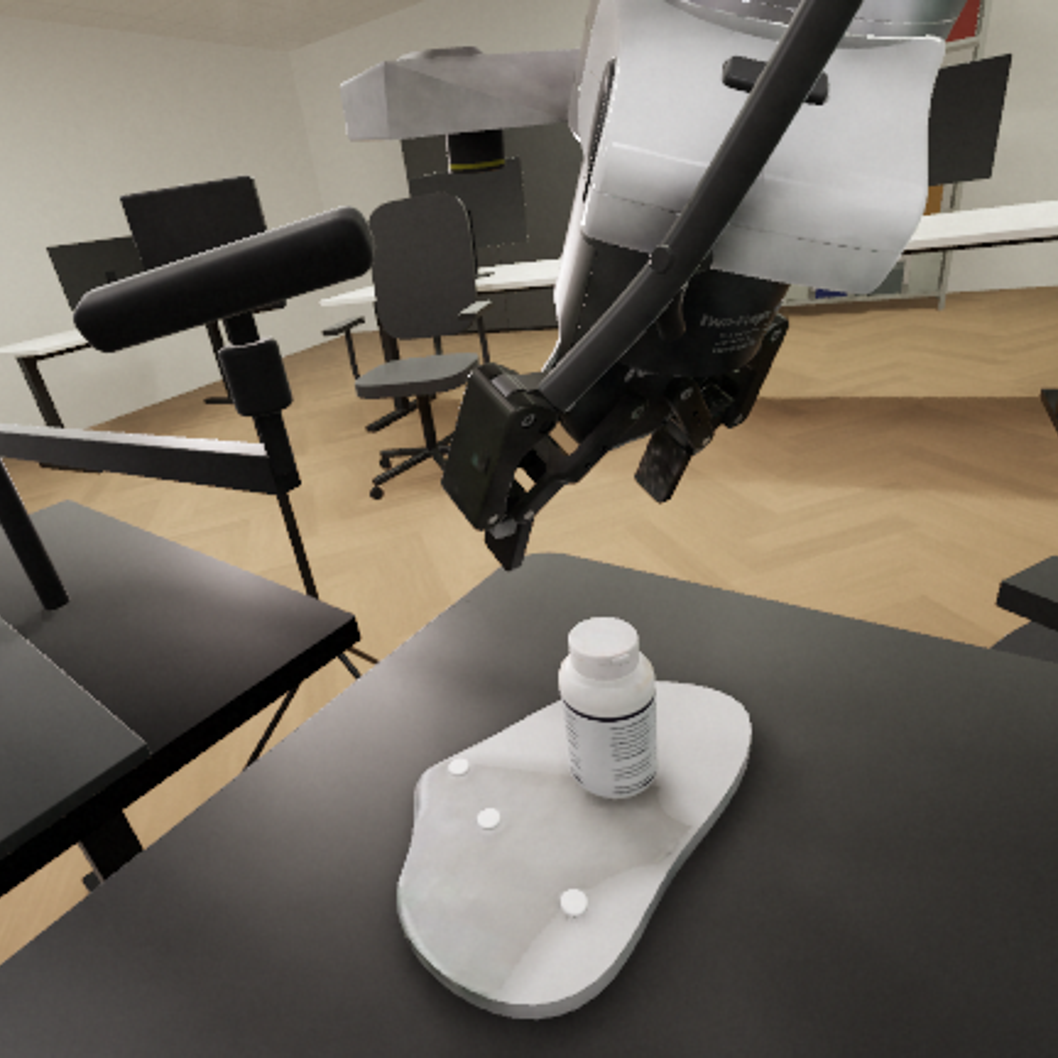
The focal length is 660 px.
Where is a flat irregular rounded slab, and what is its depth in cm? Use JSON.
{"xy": [557, 880], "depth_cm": 35.4}
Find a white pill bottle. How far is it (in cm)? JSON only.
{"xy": [613, 770], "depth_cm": 38.1}
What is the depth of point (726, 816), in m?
0.387
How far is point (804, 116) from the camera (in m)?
0.129
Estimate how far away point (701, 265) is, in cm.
12.9
